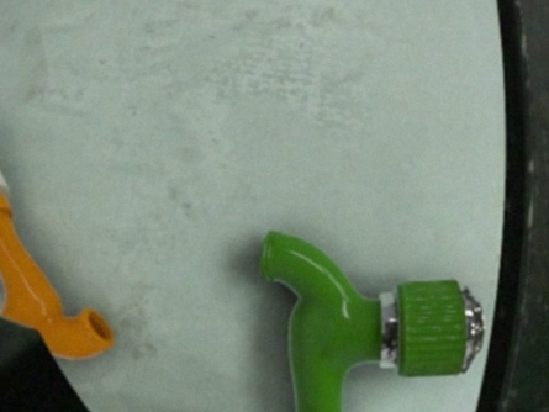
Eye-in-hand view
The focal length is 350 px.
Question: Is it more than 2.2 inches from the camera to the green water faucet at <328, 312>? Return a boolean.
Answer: true

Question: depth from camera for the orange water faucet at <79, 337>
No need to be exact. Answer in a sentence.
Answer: Looking through the camera, the orange water faucet at <79, 337> is about 5 inches away.

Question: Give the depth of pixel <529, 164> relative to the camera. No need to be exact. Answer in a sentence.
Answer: The depth of pixel <529, 164> is 5 inches.

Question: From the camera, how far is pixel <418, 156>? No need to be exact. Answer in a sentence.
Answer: The estimated depth of pixel <418, 156> from the camera is 6 inches.

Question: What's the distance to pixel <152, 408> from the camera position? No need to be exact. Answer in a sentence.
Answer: The camera is separated from pixel <152, 408> by 6 inches.

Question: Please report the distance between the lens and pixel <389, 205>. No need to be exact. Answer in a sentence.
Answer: The camera sees pixel <389, 205> at a depth of 6 inches.

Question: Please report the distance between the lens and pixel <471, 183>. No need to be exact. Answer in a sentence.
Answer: Along the camera's viewing axis, pixel <471, 183> is 6 inches out.

